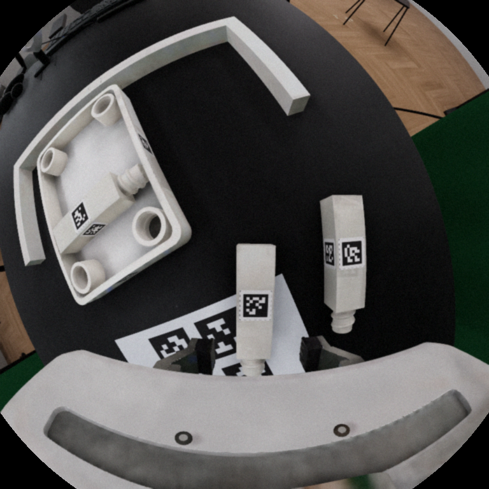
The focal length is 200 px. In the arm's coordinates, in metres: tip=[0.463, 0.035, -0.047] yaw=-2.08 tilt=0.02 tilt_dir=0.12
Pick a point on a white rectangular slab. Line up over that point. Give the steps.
White rectangular slab: at (73, 165)
Where the gripper would land: (255, 324)
Gap right in the image ≈ -0.221 m
Gap up in the image ≈ 0.162 m
Image right, in the arm's axes = (cos(yaw), sin(yaw)) = (cos(-2.08), sin(-2.08)) = (-0.487, -0.873)
Image up, in the arm's axes = (-sin(yaw), cos(yaw)) = (0.873, -0.487)
Move = gap right × image right + gap up × image up = -0.221 × (-0.487, -0.873) + 0.162 × (0.873, -0.487) = (0.249, 0.114) m
Goal = tip + move = (0.463, 0.035) + (0.249, 0.114) = (0.712, 0.149) m
Distance to move = √(0.249² + 0.114²) = 0.274 m
Lined up to begin with (within 0.02 m)? 0.274 ≥ 0.02, so no
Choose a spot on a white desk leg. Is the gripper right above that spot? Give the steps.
White desk leg: at (342, 272)
Where the gripper would land: (255, 324)
Gap right in the image ≈ 0.072 m
Gap up in the image ≈ 0.043 m
Image right, in the arm's axes = (cos(yaw), sin(yaw)) = (cos(-2.08), sin(-2.08)) = (-0.487, -0.873)
Image up, in the arm's axes = (-sin(yaw), cos(yaw)) = (0.873, -0.487)
Move = gap right × image right + gap up × image up = 0.072 × (-0.487, -0.873) + 0.043 × (0.873, -0.487) = (0.002, -0.084) m
Goal = tip + move = (0.463, 0.035) + (0.002, -0.084) = (0.465, -0.049) m
Distance to move = √(0.002² + (-0.084)²) = 0.084 m
Lined up (within 0.02 m)? 0.084 ≥ 0.02, so no
